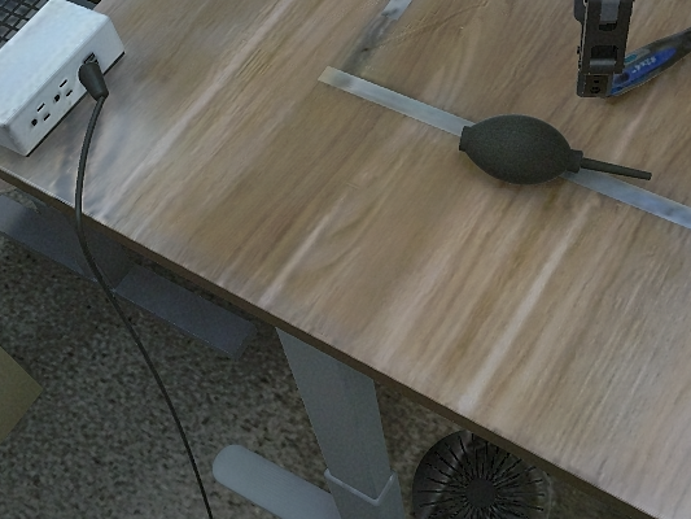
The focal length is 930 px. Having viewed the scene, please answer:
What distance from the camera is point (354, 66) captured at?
2.697ft

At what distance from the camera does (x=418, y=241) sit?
2.360 ft

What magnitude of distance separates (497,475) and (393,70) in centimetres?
86.2

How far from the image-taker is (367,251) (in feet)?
2.365

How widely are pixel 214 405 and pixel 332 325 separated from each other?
3.218 feet

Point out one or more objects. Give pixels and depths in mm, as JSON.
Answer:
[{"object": "blue handled screwdriver", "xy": [641, 73], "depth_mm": 751}, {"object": "black air blower", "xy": [516, 140], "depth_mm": 693}]

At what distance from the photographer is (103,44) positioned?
0.834m

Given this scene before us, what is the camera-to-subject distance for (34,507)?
61.74 inches

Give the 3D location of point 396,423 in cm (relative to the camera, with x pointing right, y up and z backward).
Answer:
(8.5, -27.7, -156.5)

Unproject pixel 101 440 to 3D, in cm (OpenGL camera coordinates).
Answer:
(-42.6, -31.6, -161.7)

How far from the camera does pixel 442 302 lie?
0.689 meters

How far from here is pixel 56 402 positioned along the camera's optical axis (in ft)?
5.466

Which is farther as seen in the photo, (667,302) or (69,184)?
(69,184)

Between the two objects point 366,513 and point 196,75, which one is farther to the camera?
point 366,513

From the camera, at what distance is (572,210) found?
71.6cm

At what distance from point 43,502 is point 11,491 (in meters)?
0.066

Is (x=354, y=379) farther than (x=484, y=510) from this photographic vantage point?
No

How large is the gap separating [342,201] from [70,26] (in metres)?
0.302
